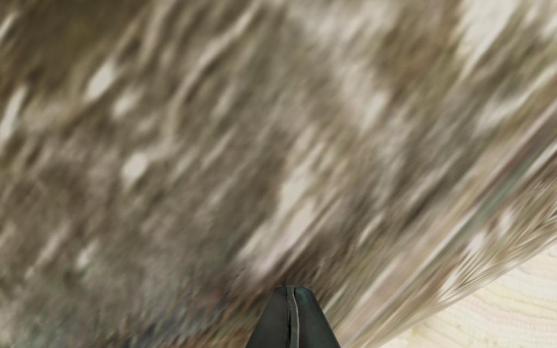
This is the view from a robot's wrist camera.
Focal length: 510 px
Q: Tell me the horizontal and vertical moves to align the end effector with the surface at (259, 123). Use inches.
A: Jog 0.2in to the left and 1.5in up.
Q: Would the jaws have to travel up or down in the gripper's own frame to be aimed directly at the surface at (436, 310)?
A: Move down.
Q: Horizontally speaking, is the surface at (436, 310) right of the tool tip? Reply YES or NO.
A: YES
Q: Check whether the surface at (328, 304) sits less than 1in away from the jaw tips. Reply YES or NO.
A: YES
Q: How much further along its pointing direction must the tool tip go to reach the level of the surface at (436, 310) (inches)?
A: Looks like 1.2in.
